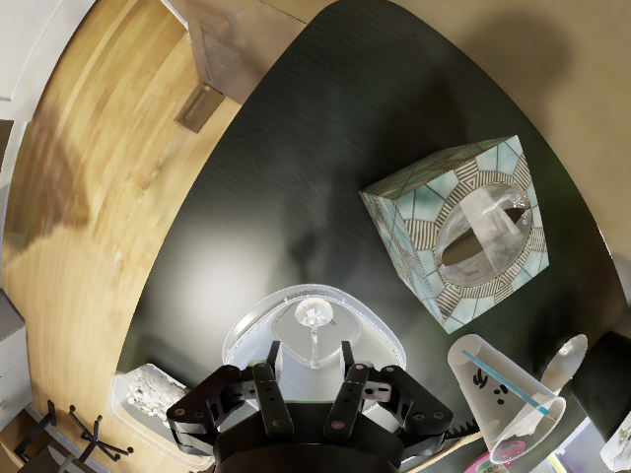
**which way to nudge the arm for the clear plastic container @ <140, 429>, left or right**
left

**Q: lateral offset of the surface at <344, 262> from the end effector's fingertips. Round it.**
right: 4 centimeters

**Say the depth of the clear plastic container @ <140, 429>. Round it.**
30 centimeters

**If I want the fingers aimed exactly at the surface at <325, 48>, how do I shift them without going forward? Round it.**
right: 1 centimeter; up: 29 centimeters

**What's the approach-axis offset to the surface at <198, 349> from the fingertips? Round it.**
12 centimeters

**Where do I need to move, side to side and up and down, to be pointing at the surface at <198, 349>? Round it.**
left: 16 centimeters; down: 8 centimeters

**how far ahead along the gripper direction is the surface at <325, 48>
Round it.**
8 centimeters

